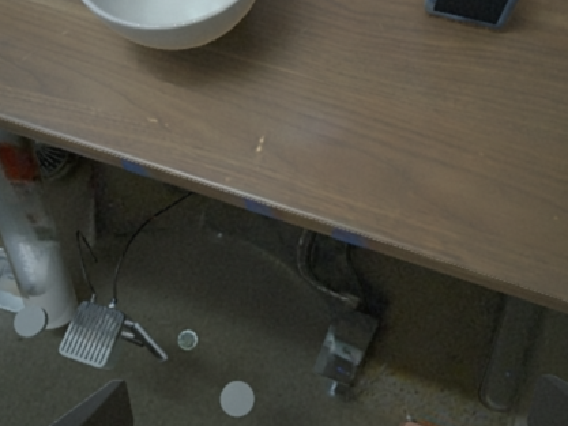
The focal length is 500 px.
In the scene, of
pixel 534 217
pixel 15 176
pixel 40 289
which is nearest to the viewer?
pixel 534 217

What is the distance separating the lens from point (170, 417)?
1.111 metres

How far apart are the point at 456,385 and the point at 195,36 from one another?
3.364ft

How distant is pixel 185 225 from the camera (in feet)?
4.204

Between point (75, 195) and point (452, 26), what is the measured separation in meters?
1.148

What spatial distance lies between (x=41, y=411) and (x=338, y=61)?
109.9 centimetres

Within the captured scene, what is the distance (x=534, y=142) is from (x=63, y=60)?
1.199ft

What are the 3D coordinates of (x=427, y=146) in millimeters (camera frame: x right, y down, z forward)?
(103, -48, 367)

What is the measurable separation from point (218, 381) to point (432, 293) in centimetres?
54.2

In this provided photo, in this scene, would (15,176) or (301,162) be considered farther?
(15,176)

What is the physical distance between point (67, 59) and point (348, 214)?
258 mm

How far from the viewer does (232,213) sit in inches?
50.79

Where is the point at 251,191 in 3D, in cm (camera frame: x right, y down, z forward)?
(-2.3, -1.5, 35.8)

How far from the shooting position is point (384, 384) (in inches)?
44.29

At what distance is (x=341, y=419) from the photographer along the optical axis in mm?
1100

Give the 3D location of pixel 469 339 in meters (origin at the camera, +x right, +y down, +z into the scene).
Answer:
(0.424, 0.291, 1.156)

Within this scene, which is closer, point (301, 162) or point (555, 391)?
point (555, 391)

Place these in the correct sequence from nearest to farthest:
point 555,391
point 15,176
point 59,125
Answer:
point 555,391 → point 59,125 → point 15,176

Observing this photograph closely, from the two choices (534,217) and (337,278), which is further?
(337,278)

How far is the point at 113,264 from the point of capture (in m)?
1.248

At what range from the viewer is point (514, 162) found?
36.0cm

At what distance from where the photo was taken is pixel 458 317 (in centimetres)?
117.5

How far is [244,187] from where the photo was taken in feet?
1.179
